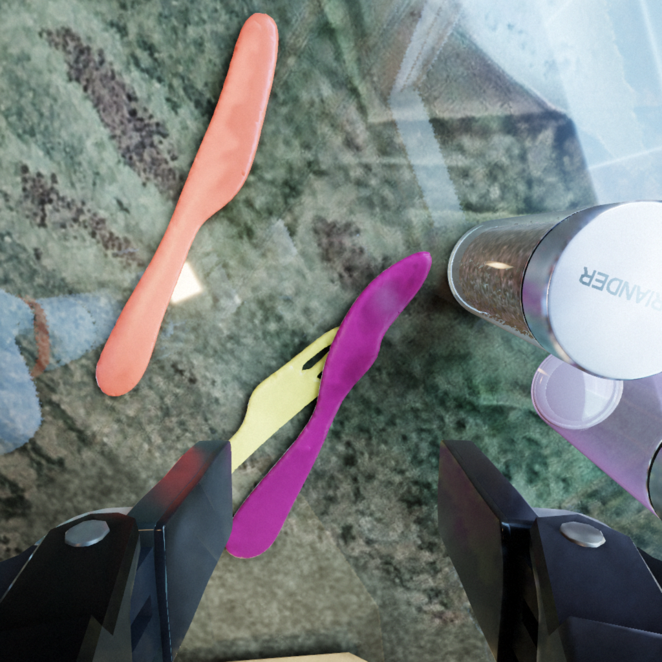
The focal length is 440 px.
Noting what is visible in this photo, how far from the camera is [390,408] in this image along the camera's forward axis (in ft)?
0.68

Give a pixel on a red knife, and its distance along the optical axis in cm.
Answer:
(243, 96), 17.4 cm

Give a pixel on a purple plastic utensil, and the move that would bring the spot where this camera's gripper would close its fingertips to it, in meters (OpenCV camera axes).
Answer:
(395, 288), offset (0.028, -0.053, 0.088)

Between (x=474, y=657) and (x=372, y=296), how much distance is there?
20.6 centimetres

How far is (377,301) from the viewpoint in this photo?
0.618 ft

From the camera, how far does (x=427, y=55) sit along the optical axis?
0.580 ft

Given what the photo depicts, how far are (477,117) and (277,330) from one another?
0.12m

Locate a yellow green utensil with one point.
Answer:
(297,383)

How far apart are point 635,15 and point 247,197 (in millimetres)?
172

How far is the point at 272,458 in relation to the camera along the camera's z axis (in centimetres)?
21.3

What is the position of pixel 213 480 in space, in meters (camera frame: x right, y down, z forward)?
(-0.022, 0.029, 0.084)

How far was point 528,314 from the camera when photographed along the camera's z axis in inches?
4.50

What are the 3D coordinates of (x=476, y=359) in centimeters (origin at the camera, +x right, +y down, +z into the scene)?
(6.8, 1.3, 20.2)

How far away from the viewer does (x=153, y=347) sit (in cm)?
19.9

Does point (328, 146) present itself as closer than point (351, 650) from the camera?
Yes

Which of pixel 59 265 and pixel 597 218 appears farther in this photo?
pixel 59 265

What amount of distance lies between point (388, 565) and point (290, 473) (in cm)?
7.4

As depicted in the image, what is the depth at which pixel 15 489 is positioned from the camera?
0.709 feet

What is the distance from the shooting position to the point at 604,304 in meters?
0.10

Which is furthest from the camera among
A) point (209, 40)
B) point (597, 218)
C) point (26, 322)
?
point (26, 322)
